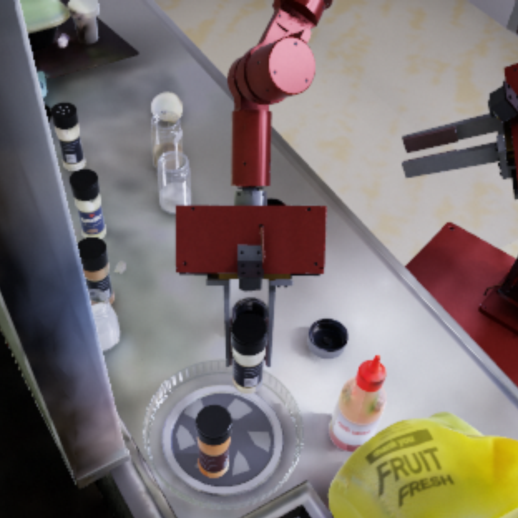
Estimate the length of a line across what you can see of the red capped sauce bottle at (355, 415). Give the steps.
Physical span ≈ 5.6 cm
Opposite edges: (333, 408), (379, 423)
Span in pixels = √((379 - 333)² + (423 - 408)²) = 48 px
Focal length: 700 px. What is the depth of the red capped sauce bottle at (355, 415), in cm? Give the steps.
Distance from the camera = focal length × physical span / span in pixels = 700 × 5.6 / 48 = 81.7 cm
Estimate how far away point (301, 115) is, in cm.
243.4
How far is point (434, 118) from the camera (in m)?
2.430
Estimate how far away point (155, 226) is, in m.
1.109
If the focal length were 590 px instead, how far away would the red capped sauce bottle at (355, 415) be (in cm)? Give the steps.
Distance from the camera = focal length × physical span / span in pixels = 590 × 5.6 / 48 = 68.8 cm
